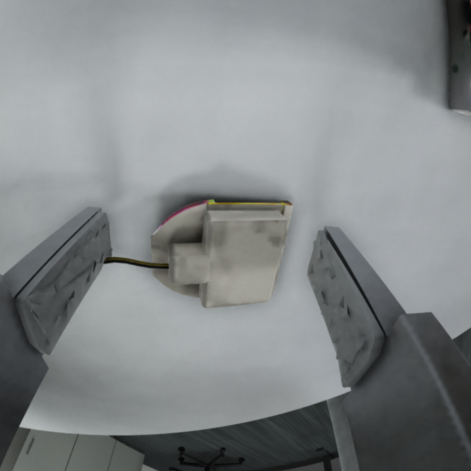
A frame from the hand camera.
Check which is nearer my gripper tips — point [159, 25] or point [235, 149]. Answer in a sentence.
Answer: Given point [159, 25] and point [235, 149], the closer one to the gripper is point [235, 149].
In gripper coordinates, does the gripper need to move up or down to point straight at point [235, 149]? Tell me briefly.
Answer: It's up in the gripper's frame.
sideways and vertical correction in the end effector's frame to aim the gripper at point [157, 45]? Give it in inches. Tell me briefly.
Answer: You'd move 0.6 inches to the left and 2.2 inches up.
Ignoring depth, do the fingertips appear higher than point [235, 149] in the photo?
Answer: No.
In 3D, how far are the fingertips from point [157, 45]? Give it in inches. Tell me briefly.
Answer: The distance separating point [157, 45] from the fingertips is 2.3 inches.
